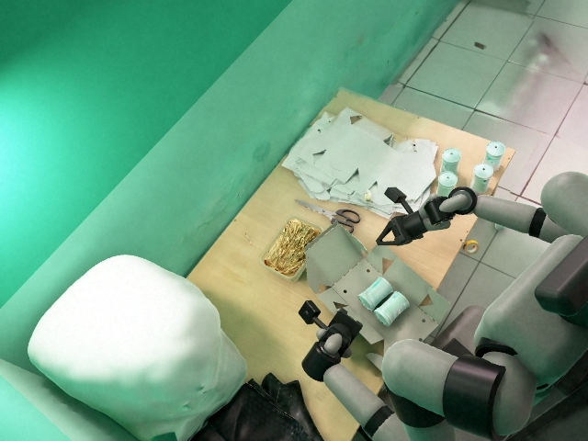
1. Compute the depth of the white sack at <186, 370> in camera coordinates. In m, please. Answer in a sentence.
The distance from the camera to the white sack at <186, 370> is 0.94 metres.
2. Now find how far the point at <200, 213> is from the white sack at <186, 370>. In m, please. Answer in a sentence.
The Euclidean distance from the white sack at <186, 370> to the point at <200, 213> measures 0.53 metres.
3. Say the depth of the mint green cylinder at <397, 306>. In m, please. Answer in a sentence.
By my estimate, the mint green cylinder at <397, 306> is 1.25 metres from the camera.
